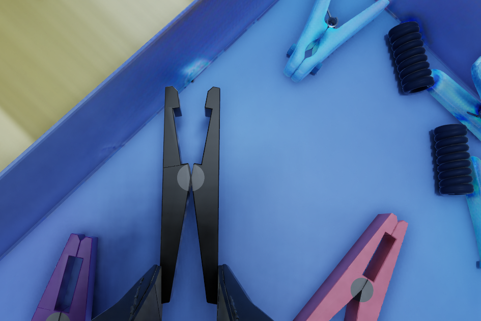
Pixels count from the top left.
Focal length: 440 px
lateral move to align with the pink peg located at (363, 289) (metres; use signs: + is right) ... 0.064
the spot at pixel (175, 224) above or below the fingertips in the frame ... above
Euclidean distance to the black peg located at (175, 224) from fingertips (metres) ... 0.012
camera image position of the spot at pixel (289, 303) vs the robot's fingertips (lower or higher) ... lower
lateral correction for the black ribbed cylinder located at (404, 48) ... right
